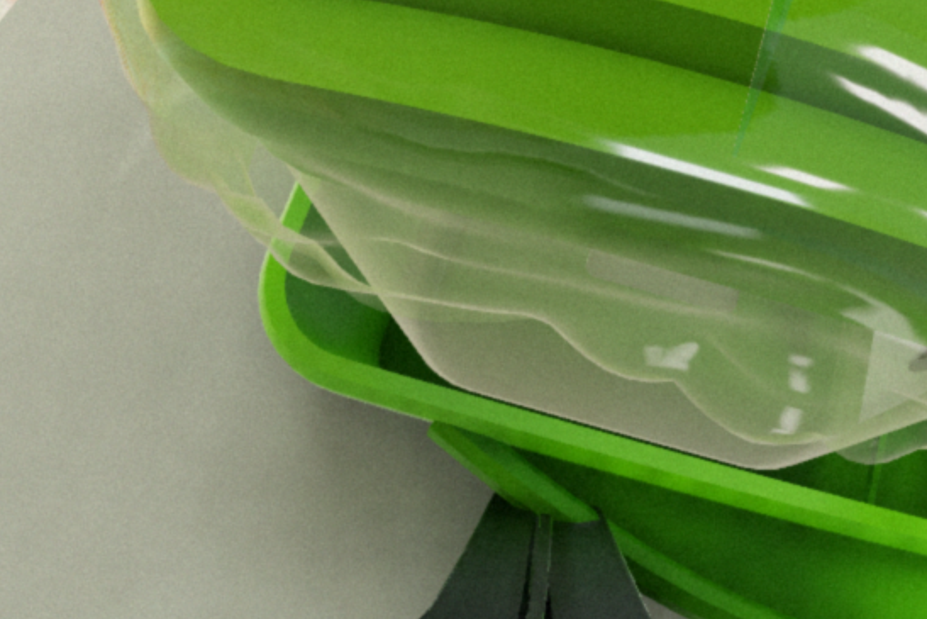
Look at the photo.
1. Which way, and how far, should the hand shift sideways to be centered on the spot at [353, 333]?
Left by 24 millimeters.
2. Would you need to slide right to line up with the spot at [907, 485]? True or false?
True.
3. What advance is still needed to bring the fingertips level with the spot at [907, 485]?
11 millimeters.
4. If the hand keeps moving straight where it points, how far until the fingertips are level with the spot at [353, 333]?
19 millimeters.
